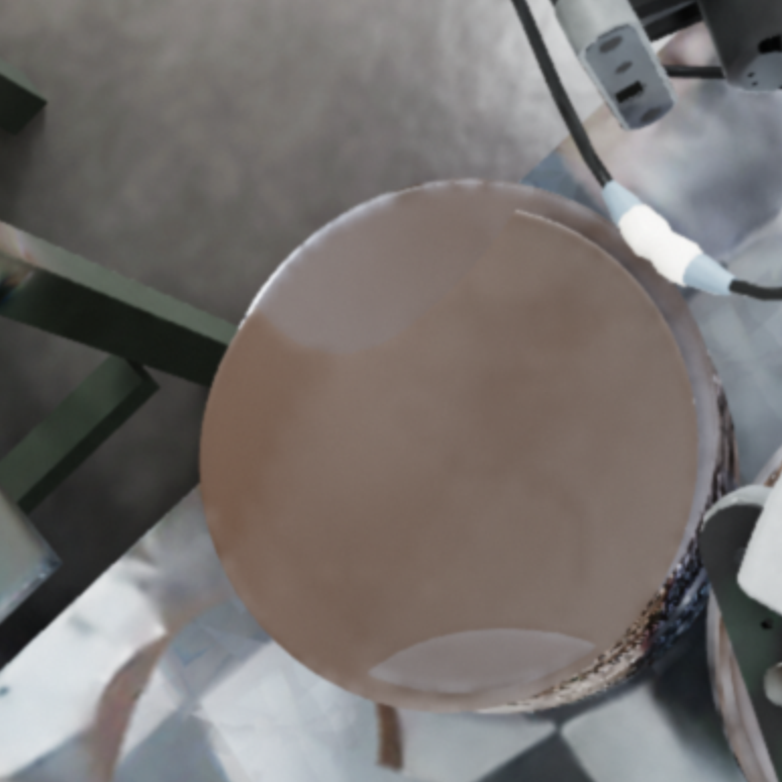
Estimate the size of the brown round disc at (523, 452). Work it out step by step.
True size ≈ 23.0 cm
Opposite edges: (222, 565), (692, 390)
Size in the image = √((692 − 222)² + (565 − 390)²) = 502 px
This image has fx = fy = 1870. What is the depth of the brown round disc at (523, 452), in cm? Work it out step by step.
Distance = focal length × true size / size in the image = 1870 × 23.0 / 502 = 85.7 cm
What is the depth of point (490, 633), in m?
0.83
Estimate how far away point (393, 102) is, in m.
1.83
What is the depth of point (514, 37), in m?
1.80
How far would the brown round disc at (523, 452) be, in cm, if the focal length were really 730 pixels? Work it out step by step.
Distance = focal length × true size / size in the image = 730 × 23.0 / 502 = 33.4 cm
